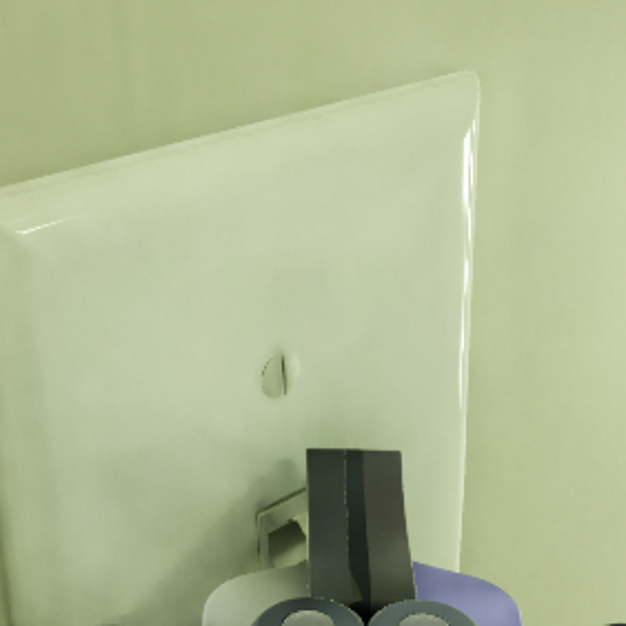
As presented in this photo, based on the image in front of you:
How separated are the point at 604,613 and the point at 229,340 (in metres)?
0.14

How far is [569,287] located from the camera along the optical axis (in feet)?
0.73

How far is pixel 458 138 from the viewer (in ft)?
0.59

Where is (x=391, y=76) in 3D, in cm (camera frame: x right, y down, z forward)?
(1.0, -3.1, 17.6)

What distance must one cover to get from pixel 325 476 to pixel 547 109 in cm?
7.3

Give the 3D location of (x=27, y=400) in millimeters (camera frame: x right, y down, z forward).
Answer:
(-31, 10, 142)

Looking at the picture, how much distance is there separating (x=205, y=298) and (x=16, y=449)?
1.13 inches

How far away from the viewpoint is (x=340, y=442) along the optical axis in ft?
0.60

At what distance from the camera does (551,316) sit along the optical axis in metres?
0.22

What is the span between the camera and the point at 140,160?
14.7 centimetres

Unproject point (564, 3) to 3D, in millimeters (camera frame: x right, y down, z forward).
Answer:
(38, -46, 199)

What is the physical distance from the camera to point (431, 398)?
192 millimetres

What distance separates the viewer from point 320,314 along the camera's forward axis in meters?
0.17

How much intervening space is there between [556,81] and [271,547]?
8.4cm

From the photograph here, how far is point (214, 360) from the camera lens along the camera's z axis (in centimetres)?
16.1

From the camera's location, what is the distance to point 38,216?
0.14m
